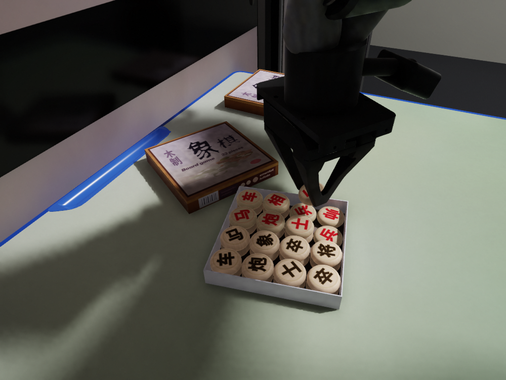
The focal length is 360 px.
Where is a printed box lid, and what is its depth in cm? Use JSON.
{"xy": [225, 159], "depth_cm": 41.3}
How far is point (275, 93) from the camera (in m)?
0.292
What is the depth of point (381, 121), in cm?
25.3
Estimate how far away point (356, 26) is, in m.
0.234
